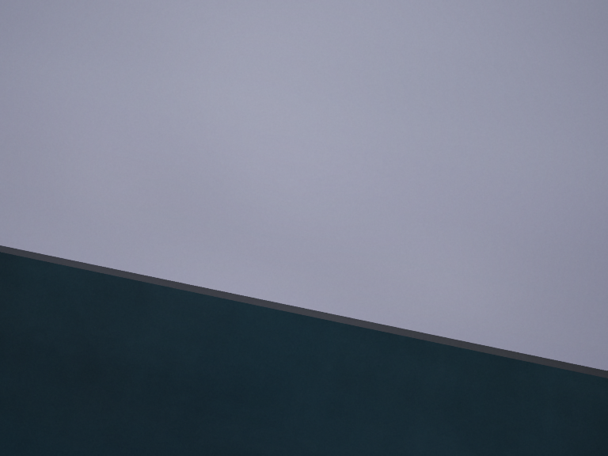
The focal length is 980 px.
Checking: how far is the spot at (225, 440) from my camera right now? Use centimeters.
about 166 cm
So how far away from us is the spot at (514, 365) in this picture? Use centimeters.
about 174 cm
What is the distance between the camera and the spot at (204, 408)? Use centimeters.
about 170 cm
please estimate depth for the spot at (174, 384)
Use centimeters.
about 173 cm
